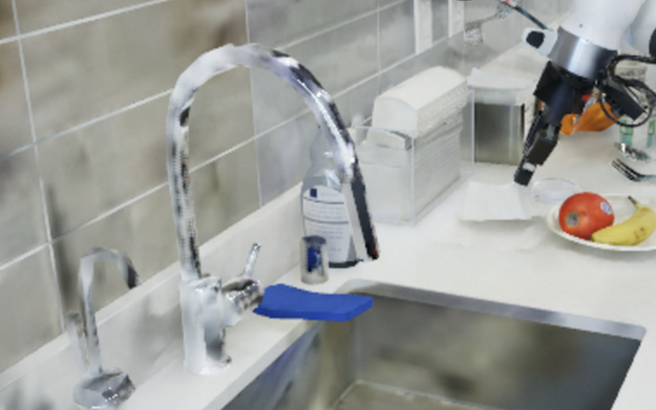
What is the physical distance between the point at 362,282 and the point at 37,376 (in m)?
0.524

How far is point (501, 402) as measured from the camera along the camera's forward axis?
1376 millimetres

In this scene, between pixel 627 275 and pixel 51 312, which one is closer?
pixel 51 312

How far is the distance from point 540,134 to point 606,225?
0.178 meters

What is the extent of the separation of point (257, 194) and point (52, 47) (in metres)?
0.439

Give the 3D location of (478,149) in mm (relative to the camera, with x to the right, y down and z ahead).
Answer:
(275, -101, 1873)

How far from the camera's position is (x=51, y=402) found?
1.037 metres

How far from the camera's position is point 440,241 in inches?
60.08

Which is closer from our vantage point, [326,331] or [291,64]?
[291,64]

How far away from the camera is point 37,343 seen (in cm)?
103.7

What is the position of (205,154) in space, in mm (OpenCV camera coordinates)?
(-150, -61, 1265)

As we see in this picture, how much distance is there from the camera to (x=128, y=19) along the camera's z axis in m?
1.106

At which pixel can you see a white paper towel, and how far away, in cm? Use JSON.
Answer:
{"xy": [511, 220], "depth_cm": 159.1}

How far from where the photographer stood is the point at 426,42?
184.8 centimetres

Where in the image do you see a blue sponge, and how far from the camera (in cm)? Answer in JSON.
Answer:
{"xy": [314, 307], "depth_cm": 131.2}

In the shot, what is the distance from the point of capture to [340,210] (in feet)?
4.625

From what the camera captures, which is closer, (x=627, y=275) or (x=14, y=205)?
(x=14, y=205)

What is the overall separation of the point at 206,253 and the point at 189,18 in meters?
0.282

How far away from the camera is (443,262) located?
1.457 m
